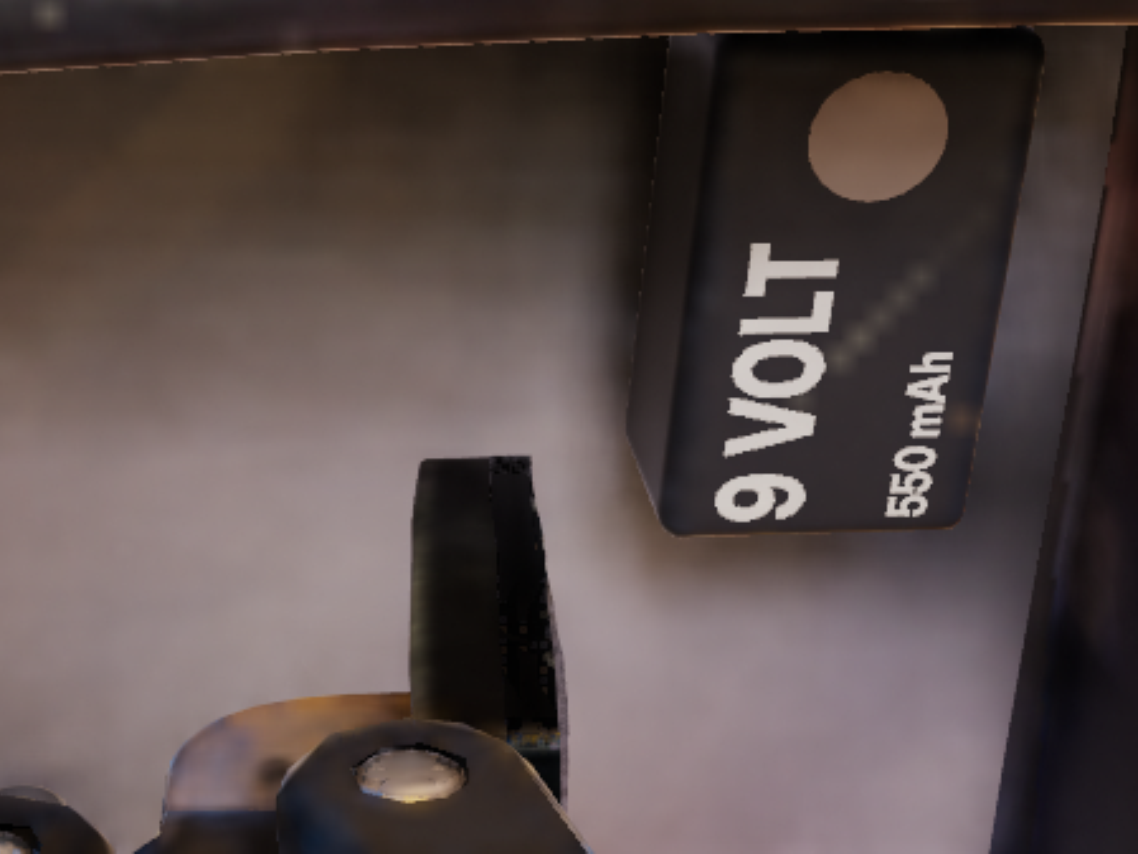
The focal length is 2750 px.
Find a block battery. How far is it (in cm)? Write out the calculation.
Position in the image: (840, 345)
Edge pixels: (643, 257), (1003, 298)
Size in the image = sqrt((1003 - 643)^2 + (298 - 257)^2) = 362 px
Physical size ≈ 2.9 cm
Distance from the camera = focal length * physical size / size in the image = 2750 * 2.9 / 362 = 22.0 cm
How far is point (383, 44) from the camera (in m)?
0.165
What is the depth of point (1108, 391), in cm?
24.3
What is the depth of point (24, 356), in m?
0.225
